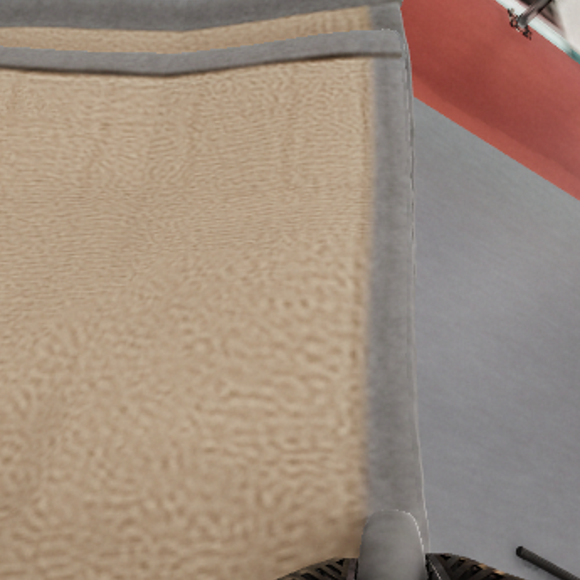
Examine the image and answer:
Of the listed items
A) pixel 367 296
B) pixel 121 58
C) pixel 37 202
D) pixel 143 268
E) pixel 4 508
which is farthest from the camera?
pixel 121 58

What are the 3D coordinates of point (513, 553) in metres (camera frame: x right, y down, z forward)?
(0.423, 0.500, 1.618)

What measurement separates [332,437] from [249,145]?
0.112 meters

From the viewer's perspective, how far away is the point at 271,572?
149mm

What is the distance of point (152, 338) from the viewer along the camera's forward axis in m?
0.209

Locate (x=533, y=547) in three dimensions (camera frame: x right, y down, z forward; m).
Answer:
(0.474, 0.501, 1.662)

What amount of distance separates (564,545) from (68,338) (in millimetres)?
1697

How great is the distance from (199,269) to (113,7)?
13.9 centimetres

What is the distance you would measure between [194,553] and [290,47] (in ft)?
0.586

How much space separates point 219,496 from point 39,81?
6.73 inches

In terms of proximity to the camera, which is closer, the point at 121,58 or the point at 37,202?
the point at 37,202

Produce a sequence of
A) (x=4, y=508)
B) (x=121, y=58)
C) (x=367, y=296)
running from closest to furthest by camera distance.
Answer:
(x=4, y=508)
(x=367, y=296)
(x=121, y=58)

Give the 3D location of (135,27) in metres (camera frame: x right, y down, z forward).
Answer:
(-0.053, -0.090, 0.315)

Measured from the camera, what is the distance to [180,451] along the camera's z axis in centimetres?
18.2

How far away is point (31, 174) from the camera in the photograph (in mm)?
264

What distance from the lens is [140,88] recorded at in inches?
11.23

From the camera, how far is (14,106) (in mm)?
280

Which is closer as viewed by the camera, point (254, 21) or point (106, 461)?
point (106, 461)

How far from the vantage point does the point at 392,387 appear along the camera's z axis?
18.6 centimetres

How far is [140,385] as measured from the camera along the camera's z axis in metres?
0.199

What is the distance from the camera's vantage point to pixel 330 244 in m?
0.223

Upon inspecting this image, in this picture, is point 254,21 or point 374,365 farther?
point 254,21

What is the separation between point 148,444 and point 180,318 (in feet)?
0.123
